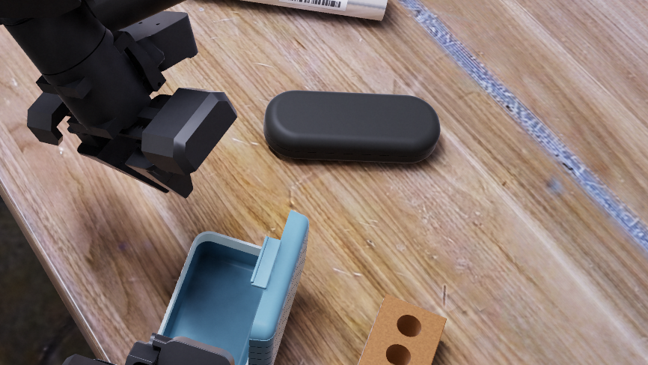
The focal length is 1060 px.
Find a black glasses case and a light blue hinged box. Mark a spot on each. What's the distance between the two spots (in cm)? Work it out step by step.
Black glasses case: pixel (352, 130), depth ≈ 95.8 cm
Light blue hinged box: pixel (209, 294), depth ≈ 89.1 cm
Difference across the image ≈ 19.2 cm
Depth difference = 95.8 - 89.1 = 6.7 cm
Total distance = sqrt(difference across the image^2 + depth difference^2) = sqrt(19.2^2 + 6.7^2) = 20.3 cm
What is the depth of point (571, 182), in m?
0.979
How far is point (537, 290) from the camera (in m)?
0.911
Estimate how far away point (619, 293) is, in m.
0.913
